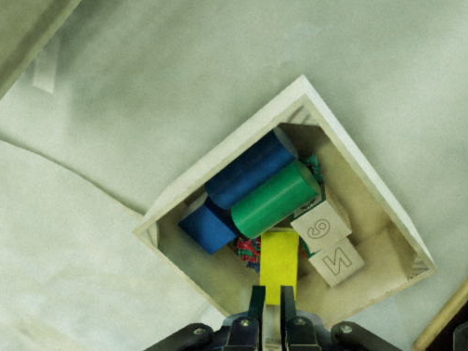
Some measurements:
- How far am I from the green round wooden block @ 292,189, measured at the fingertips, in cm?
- Roughly 6.7 cm.
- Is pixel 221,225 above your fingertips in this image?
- Yes.
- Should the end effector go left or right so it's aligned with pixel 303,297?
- Right.
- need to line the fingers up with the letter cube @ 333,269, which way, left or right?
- Right.
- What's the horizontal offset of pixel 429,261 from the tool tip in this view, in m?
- Right: 0.090 m.
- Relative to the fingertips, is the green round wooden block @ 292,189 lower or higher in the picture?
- Higher.
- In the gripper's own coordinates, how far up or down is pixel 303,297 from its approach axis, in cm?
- Down: 3.2 cm.
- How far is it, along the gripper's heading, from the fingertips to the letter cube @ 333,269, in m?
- Roughly 0.048 m.
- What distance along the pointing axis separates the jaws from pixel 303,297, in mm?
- Roughly 69 mm.
